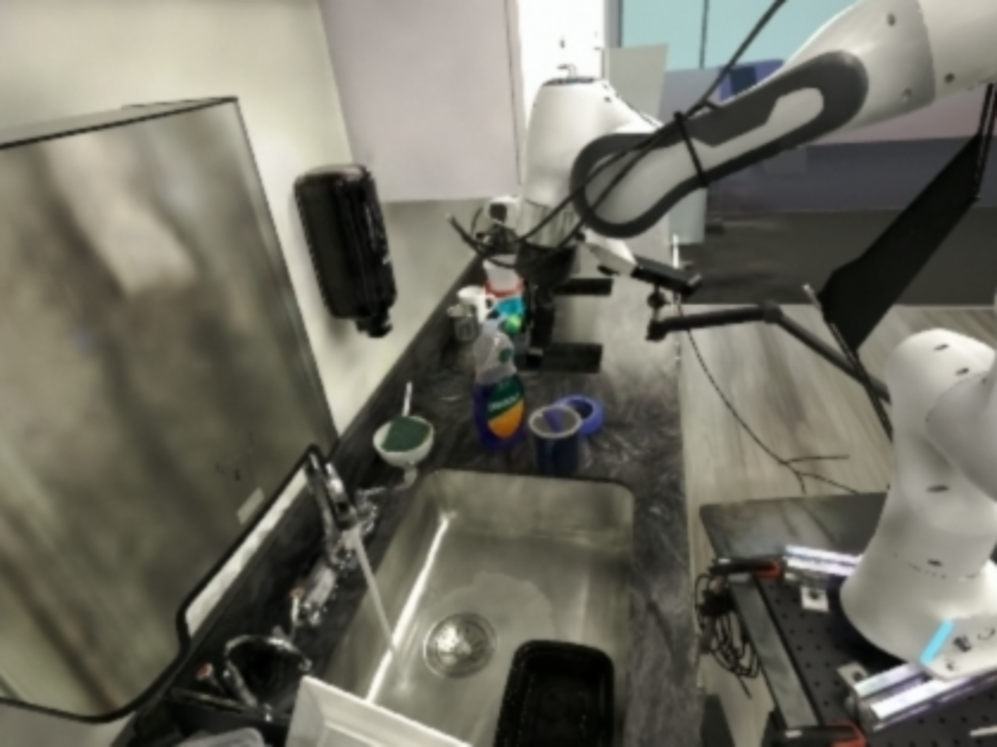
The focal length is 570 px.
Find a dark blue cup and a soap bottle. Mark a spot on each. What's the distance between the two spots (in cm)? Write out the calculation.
Dark blue cup: at (550, 422), depth: about 103.2 cm
Soap bottle: at (503, 429), depth: about 111.5 cm
Offset across the image: about 8.9 cm
Depth offset = 111.5 - 103.2 = 8.3 cm
Straight-line distance = sqrt(offset across the image^2 + depth offset^2) = sqrt(8.9^2 + 8.3^2) = 12.2 cm
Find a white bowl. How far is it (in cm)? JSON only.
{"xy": [417, 455], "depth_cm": 108.7}
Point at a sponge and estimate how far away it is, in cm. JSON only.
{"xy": [419, 431], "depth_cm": 112.0}
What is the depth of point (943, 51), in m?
0.459
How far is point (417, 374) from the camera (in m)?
1.361
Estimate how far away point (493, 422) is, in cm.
109.7
